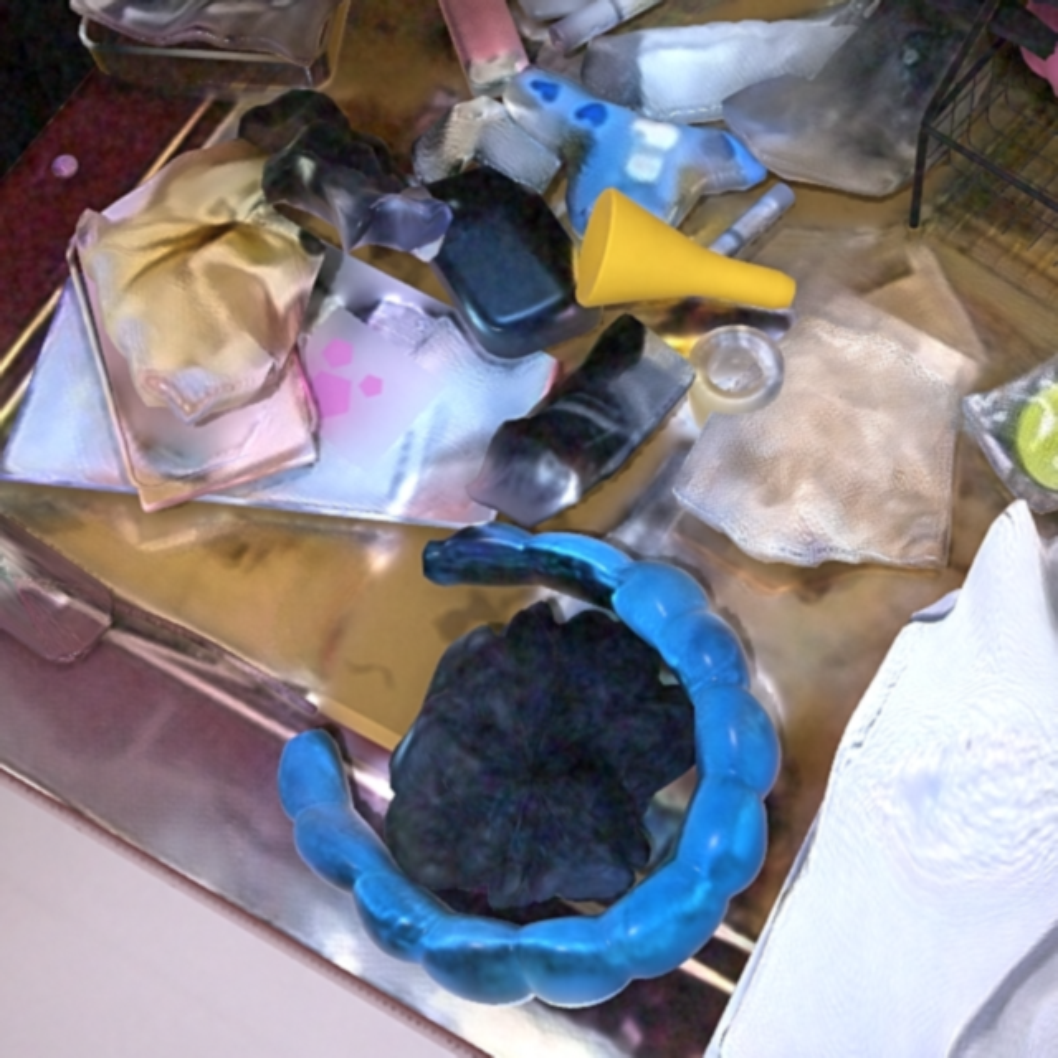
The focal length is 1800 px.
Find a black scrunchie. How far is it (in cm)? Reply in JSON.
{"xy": [589, 743], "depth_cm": 63.9}
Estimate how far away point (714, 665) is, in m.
0.61
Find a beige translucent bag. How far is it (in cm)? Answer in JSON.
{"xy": [840, 438], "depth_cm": 69.3}
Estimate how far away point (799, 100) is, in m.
0.74
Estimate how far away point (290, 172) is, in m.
0.70
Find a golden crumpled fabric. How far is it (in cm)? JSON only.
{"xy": [179, 303], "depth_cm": 71.0}
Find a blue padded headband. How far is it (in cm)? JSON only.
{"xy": [602, 962], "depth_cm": 57.9}
